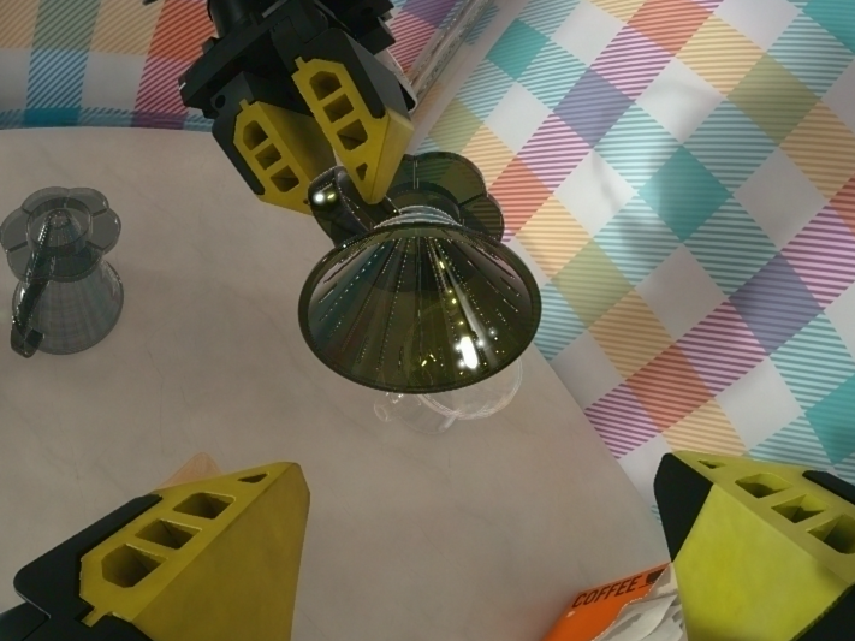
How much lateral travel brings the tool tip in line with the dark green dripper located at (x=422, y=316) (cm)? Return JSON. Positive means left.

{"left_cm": 2.7}

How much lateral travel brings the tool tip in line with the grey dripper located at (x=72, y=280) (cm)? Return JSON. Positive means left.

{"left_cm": 24.8}

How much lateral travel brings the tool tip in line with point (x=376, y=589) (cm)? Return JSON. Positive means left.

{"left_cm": 6.7}

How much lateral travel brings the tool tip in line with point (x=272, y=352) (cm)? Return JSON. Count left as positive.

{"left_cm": 16.8}

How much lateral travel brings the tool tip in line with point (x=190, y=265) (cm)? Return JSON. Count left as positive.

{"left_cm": 25.8}

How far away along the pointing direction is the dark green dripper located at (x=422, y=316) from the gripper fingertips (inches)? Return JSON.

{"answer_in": 5.3}

